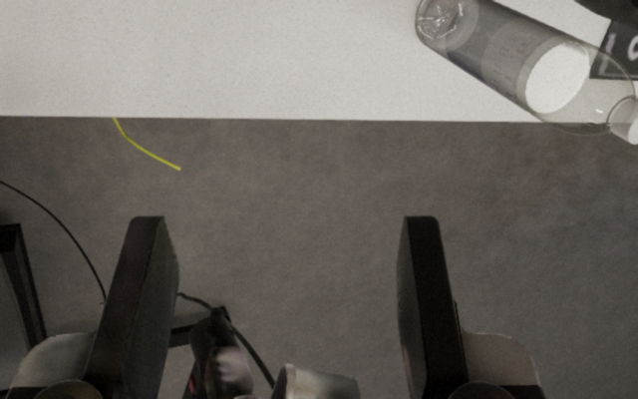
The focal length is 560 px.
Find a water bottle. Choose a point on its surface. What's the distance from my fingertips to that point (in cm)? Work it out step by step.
Where the fingertips would meet: pixel (288, 234), depth ≈ 12.7 cm
Water bottle: pixel (515, 51), depth ≈ 48.4 cm
Ahead = object depth − fingertip depth = 48.4 − 12.7 = 35.7 cm
Right of the fingertips ≈ 17.6 cm
Down from the fingertips ≈ -13.5 cm
Straight-line distance = √(ahead² + right² + down²) = √(35.7² + 17.6² + (-13.5)²) = 42.0 cm
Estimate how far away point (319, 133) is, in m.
1.71
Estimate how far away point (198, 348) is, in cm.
38.4
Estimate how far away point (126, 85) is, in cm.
55.5
